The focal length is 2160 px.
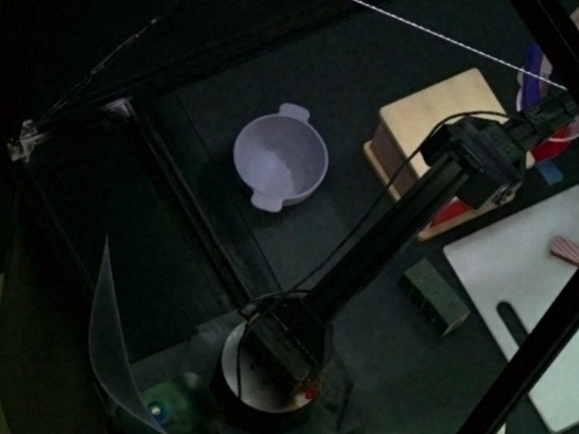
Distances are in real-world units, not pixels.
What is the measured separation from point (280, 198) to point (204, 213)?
3.85 inches

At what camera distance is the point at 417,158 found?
104.79 inches

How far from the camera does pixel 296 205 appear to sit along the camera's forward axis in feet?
8.957

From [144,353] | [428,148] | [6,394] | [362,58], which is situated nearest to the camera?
[428,148]

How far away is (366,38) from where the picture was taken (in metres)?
2.852

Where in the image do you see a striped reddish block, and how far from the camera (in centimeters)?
(566,246), 275.3 centimeters

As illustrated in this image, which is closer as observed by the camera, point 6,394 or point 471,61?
point 471,61

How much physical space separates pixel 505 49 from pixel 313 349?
0.625 m

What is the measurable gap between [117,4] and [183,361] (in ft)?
1.416

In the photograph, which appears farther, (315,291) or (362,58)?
(362,58)

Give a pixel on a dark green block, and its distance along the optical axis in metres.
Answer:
(437,302), 2.665 metres

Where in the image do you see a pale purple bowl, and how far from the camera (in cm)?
(274, 154), 275.2 cm

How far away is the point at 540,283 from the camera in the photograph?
273.5 centimetres

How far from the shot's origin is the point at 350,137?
2.785 metres

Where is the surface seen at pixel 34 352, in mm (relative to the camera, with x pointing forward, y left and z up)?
(2980, 352, -188)

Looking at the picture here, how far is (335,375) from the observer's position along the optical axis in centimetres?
260.9

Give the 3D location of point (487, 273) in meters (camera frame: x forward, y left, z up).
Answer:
(2.729, -0.250, -0.071)

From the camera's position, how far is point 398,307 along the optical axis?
2695 mm

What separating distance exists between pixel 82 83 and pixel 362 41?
0.429m

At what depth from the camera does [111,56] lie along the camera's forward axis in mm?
2641
